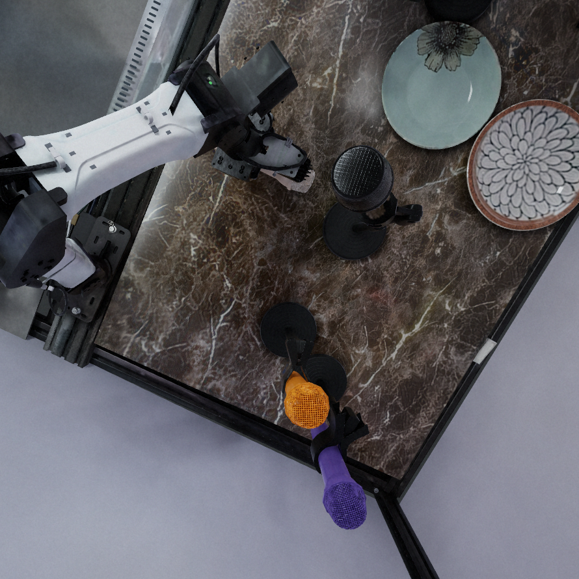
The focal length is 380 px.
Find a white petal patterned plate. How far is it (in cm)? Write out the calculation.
Pixel: (527, 173)
Edges: (522, 101), (522, 230)
Span in the image = 230 - 101 = 129 px
Real span ≈ 21.6 cm
Distance from the camera = focal length · real span / span in the image = 380 · 21.6 / 129 = 63.6 cm
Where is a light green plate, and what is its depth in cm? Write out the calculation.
Pixel: (430, 73)
Edges: (389, 59), (493, 111)
Span in the image = √((493 - 389)² + (111 - 59)²) = 116 px
Real span ≈ 19.9 cm
Distance from the camera = focal length · real span / span in the image = 380 · 19.9 / 116 = 65.2 cm
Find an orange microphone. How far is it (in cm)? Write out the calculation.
Pixel: (304, 405)
Edges: (292, 422), (316, 384)
Span in the image = √((316 - 292)² + (422 - 384)²) = 45 px
Real span ≈ 5.0 cm
Distance from the camera = focal length · real span / span in the image = 380 · 5.0 / 45 = 42.2 cm
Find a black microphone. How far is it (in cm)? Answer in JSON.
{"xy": [369, 172], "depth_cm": 26.3}
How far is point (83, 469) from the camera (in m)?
0.532
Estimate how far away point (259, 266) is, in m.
0.737
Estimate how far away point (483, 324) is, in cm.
73.8
